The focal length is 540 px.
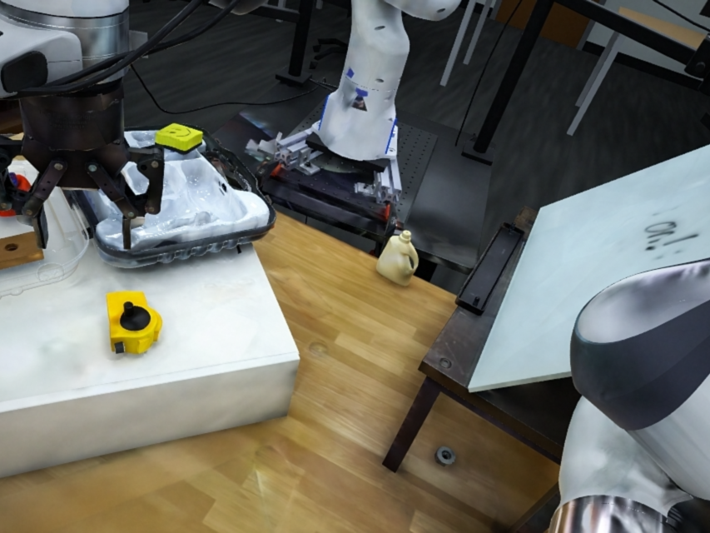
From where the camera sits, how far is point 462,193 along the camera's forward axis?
120.6cm

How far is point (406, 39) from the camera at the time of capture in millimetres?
979

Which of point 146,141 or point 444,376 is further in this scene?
point 146,141

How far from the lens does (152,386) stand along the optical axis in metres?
0.527

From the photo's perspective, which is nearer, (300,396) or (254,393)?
(254,393)

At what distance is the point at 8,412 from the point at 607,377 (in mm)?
487

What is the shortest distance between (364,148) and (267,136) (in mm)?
253

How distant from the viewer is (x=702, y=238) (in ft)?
1.653

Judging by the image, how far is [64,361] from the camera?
20.46 inches

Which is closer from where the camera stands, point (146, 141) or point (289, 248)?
point (146, 141)

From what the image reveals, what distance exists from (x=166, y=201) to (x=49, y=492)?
348mm

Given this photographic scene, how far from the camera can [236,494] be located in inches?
22.75

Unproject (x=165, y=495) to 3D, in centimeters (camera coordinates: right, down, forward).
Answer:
(-20.0, 24.0, 55.8)

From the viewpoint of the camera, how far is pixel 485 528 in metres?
0.621

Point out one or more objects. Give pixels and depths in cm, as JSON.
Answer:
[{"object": "yellow toy tape measure", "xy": [131, 319], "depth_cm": 53.9}, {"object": "brown wooden strip", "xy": [1, 258], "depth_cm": 57.2}, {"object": "cream colored bottle", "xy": [401, 269], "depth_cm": 89.4}]

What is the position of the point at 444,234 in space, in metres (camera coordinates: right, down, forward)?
(0.176, -0.063, 1.060)

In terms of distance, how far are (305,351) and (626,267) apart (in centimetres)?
41.9

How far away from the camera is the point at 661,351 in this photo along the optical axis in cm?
28.1
